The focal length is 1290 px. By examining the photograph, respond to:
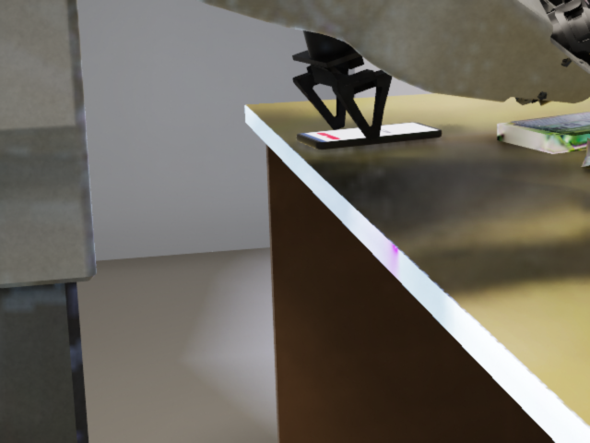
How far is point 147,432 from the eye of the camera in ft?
8.491

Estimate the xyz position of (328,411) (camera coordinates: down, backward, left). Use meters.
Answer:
(0.281, -1.913, -0.050)

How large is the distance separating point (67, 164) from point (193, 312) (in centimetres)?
233.5

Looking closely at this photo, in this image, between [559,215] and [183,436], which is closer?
[559,215]

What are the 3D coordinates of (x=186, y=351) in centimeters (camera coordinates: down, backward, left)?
(30.8, -306.6, 25.8)

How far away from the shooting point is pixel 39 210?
1.053 m

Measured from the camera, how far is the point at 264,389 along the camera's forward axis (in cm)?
279.8

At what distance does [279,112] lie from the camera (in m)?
1.751

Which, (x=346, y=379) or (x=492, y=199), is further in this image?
(x=346, y=379)

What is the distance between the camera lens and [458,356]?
6.334 feet

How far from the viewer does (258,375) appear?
288.9 cm

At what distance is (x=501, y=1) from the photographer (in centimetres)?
85.2

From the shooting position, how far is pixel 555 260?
0.970 meters

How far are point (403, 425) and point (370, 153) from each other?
2.112 feet

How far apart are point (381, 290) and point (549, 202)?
741 millimetres

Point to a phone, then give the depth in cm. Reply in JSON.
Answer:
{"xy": [326, 142], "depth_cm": 145.5}

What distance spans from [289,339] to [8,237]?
2.850 ft

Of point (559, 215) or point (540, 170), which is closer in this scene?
point (559, 215)
